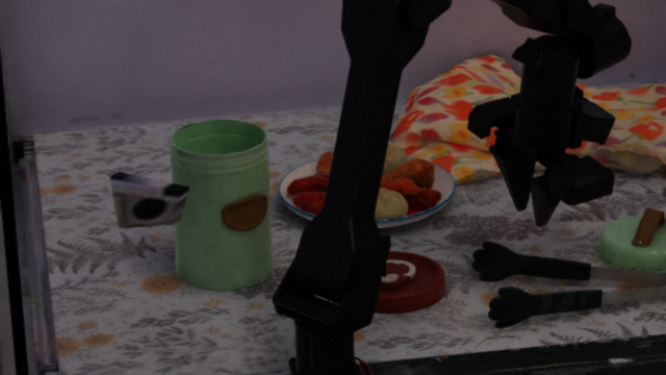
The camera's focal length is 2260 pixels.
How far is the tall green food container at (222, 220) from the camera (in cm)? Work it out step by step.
Real size ≈ 18.8 cm
Edges: (217, 119), (226, 290)
Size in the image = √((226 − 217)² + (290 − 119)²) = 171 px
Distance from the camera = focal length × real size ÷ size in the image = 2260 × 18.8 ÷ 171 = 248.5 cm
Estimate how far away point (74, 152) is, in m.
2.808
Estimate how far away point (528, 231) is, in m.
2.554
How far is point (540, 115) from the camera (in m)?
2.344
